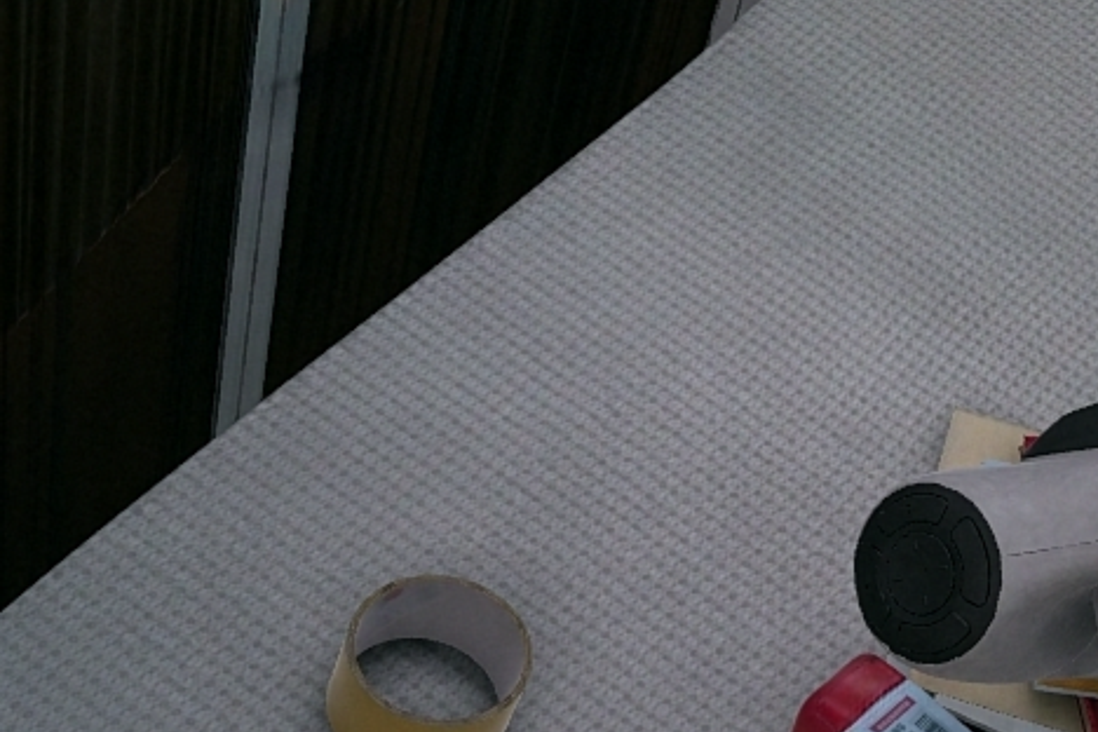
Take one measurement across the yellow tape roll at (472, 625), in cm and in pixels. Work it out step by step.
Real size: about 8.1 cm
Edges: (342, 641), (511, 713)
Size in pixels = sqrt((511 - 342)^2 + (713 - 641)^2) = 184 px
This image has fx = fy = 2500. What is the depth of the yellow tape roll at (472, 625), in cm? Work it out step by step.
Distance from the camera = focal length * real size / size in pixels = 2500 * 8.1 / 184 = 110.1 cm
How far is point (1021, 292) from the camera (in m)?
1.450
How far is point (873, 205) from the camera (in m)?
1.473
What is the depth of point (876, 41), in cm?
158.0
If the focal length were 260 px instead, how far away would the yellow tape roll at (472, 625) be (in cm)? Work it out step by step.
Distance from the camera = focal length * real size / size in pixels = 260 * 8.1 / 184 = 11.4 cm
